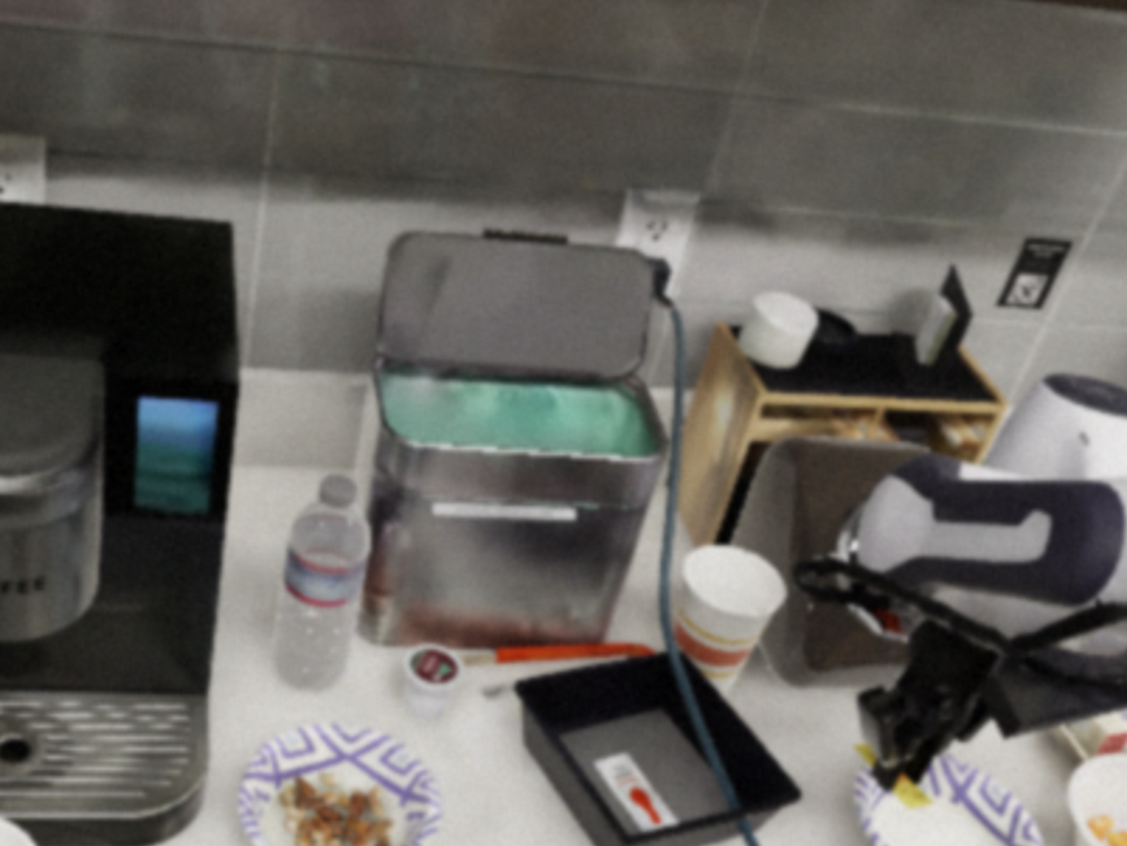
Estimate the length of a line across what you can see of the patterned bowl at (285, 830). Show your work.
True span ≈ 14.7 cm
Opposite edges: (238, 805), (440, 805)
Span in pixels = 440 - 238 = 202 px
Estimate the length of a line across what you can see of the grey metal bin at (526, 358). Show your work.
True span ≈ 35.6 cm
Opposite edges: (511, 230), (511, 649)
Span in pixels = 649 - 230 = 419 px
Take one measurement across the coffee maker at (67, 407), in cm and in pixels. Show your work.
True span ≈ 36.1 cm
Opposite edges: (42, 691), (86, 208)
Span in pixels = sqrt((86 - 42)^2 + (691 - 208)^2) = 485 px
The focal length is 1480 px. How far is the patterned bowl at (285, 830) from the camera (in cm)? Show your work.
Distance from the camera = focal length * true span / span in pixels = 1480 * 14.7 / 202 = 107.7 cm
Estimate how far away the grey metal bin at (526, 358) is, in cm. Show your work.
Distance from the camera = focal length * true span / span in pixels = 1480 * 35.6 / 419 = 125.7 cm
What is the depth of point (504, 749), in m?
1.20
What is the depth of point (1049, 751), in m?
1.30
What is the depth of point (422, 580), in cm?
122.5
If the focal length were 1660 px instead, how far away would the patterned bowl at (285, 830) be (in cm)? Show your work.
Distance from the camera = focal length * true span / span in pixels = 1660 * 14.7 / 202 = 120.8 cm
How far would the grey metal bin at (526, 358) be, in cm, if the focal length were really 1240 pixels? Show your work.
Distance from the camera = focal length * true span / span in pixels = 1240 * 35.6 / 419 = 105.4 cm
